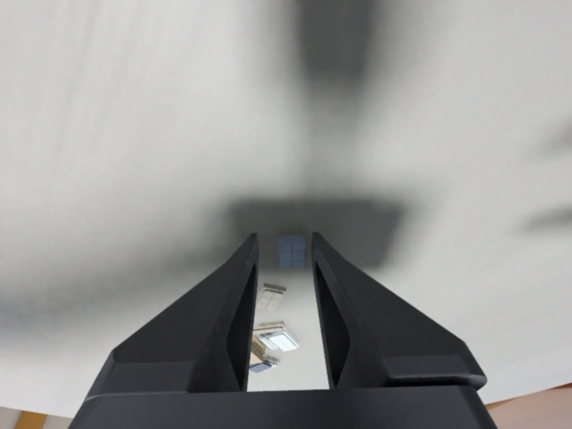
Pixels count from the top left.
Determine the distance from the pale flat tile at (279, 337) to the small beige-grey plate at (271, 299). I need it in centimeters.
The estimated distance from the small beige-grey plate at (271, 299) to the pale flat tile at (279, 337) is 5.4 centimeters.

Determine the distance from the point at (237, 426) to the blue-grey plate at (290, 246). I need it in centimeters.
The estimated distance from the blue-grey plate at (290, 246) to the point at (237, 426) is 8.9 centimeters.

Determine the distance from the point at (239, 326) to the point at (270, 307). I need it in centimeters.
The estimated distance from the point at (270, 307) to the point at (239, 326) is 7.0 centimeters.

Determine the distance from the point at (318, 299) to the point at (156, 397). I need it in centimeters.
The estimated distance from the point at (156, 397) to the point at (318, 299) is 7.5 centimeters.

Determine the distance from the point at (283, 420) to the point at (101, 409). I need it in centimeters.
The estimated distance from the point at (101, 409) to the point at (283, 420) is 3.0 centimeters.

